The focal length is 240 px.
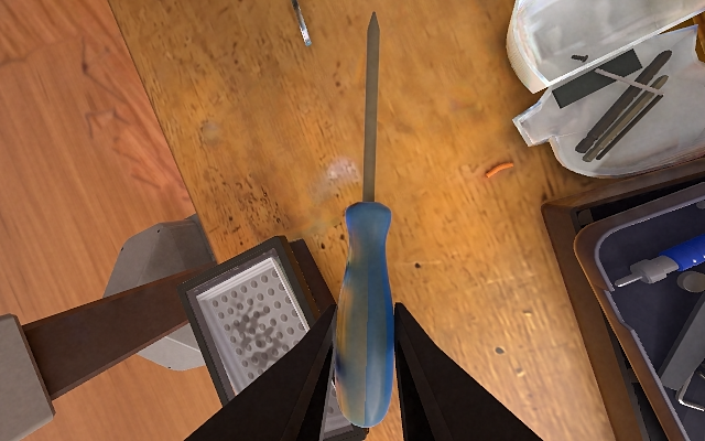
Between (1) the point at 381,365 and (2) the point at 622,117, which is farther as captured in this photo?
(2) the point at 622,117

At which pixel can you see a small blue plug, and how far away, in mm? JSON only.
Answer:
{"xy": [678, 253], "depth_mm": 113}

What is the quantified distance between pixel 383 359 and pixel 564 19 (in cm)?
21.8

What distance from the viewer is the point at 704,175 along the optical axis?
0.116m

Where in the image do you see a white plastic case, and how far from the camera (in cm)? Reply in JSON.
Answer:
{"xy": [551, 50], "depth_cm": 14.8}

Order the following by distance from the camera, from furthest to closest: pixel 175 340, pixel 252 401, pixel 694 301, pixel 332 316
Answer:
1. pixel 175 340
2. pixel 694 301
3. pixel 332 316
4. pixel 252 401

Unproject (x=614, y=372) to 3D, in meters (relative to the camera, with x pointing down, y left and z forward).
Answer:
(0.089, -0.154, 0.141)

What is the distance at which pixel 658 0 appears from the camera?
0.426 feet

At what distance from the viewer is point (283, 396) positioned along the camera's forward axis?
0.176ft

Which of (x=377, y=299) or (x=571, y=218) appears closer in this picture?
(x=377, y=299)

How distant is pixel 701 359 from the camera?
11.6 cm

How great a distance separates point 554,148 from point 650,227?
6.1cm

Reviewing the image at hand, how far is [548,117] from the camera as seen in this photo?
0.152 metres

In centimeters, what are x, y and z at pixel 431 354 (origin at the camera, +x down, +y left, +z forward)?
(3.7, -2.2, 6.6)

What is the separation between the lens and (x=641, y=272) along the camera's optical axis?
0.117 metres

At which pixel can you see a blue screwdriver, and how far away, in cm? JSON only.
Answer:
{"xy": [355, 399], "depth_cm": 10.1}

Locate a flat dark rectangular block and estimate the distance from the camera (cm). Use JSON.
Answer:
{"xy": [584, 83], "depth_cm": 14.3}

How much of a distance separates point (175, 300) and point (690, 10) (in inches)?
30.83

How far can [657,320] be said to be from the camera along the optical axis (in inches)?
4.88

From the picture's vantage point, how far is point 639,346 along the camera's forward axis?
4.37 inches

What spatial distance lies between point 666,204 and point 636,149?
5.9 cm
